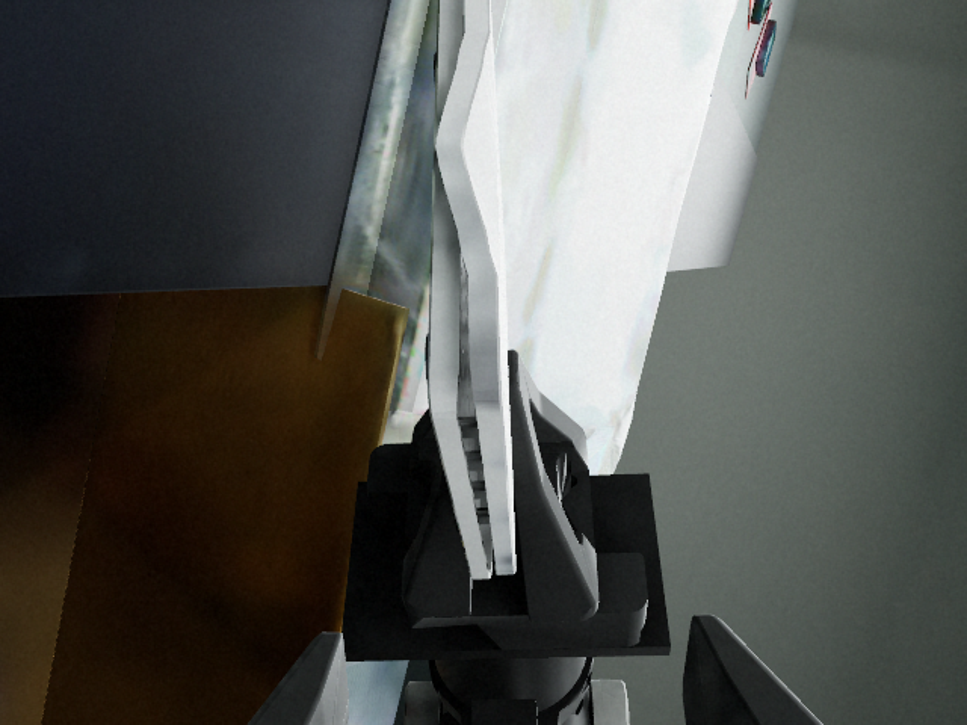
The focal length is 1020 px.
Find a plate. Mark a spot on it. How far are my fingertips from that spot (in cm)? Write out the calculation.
Where the fingertips would meet: pixel (515, 657), depth ≈ 13.2 cm
Plate: pixel (470, 182), depth ≈ 18.6 cm
Forward = object depth − fingertip depth = 18.6 − 13.2 = 5.4 cm
Right of the fingertips ≈ -0.7 cm
Down from the fingertips ≈ -7.1 cm
Distance = √(forward² + right² + down²) = √(5.4² + (-0.7)² + (-7.1)²) = 8.9 cm
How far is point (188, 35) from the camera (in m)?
0.341
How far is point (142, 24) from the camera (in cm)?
31.9
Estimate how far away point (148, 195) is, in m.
0.345
